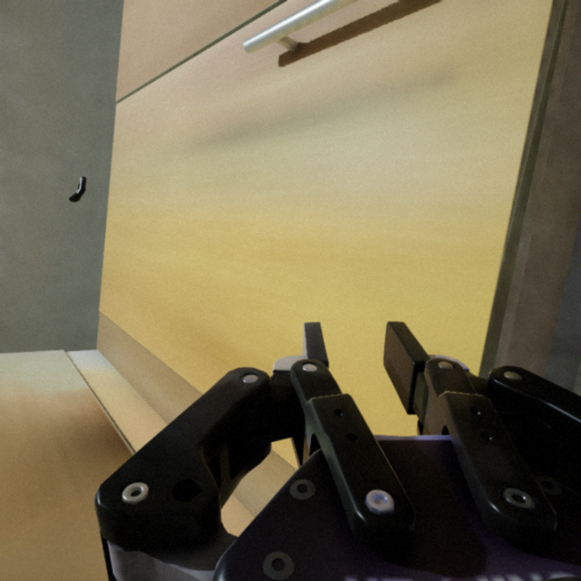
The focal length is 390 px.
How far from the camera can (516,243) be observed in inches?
8.89

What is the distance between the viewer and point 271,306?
0.38 m

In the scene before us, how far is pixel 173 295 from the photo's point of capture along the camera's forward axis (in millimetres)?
546

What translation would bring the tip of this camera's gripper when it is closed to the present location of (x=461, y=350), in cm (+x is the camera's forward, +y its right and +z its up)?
(6.2, 7.5, -1.3)

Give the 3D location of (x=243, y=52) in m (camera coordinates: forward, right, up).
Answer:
(0.427, -0.050, 0.257)

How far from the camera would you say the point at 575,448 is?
10.3 cm

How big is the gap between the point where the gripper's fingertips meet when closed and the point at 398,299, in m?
0.11

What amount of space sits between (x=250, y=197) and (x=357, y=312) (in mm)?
186

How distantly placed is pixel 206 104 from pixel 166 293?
25.7 centimetres

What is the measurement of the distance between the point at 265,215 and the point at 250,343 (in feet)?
0.42

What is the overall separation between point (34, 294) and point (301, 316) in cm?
96.4

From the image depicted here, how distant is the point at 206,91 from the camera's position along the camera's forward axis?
49.0 centimetres

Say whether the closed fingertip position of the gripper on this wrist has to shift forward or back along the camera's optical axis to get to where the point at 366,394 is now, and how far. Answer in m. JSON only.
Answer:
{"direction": "forward", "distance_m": 0.114}

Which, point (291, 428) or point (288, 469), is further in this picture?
point (288, 469)

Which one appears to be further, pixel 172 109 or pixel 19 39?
pixel 19 39

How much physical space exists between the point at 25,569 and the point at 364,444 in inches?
13.66

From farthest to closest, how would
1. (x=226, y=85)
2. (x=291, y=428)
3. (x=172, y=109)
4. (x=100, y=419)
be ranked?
(x=172, y=109) → (x=100, y=419) → (x=226, y=85) → (x=291, y=428)

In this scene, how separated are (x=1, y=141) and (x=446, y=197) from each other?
3.555ft

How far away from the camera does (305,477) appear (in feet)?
0.28

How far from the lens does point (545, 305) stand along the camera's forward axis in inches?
16.88

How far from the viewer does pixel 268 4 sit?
0.39 meters

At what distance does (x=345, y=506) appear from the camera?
0.243 feet

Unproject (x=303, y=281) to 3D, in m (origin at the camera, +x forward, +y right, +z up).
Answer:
(0.342, 0.011, 0.008)

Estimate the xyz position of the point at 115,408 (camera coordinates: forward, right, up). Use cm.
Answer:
(57.8, -25.6, -17.3)

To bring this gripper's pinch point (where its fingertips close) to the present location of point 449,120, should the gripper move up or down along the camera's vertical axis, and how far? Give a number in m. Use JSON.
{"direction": "up", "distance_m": 0.128}

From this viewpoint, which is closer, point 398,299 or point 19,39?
point 398,299

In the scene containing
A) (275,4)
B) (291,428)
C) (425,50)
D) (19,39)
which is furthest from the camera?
(19,39)
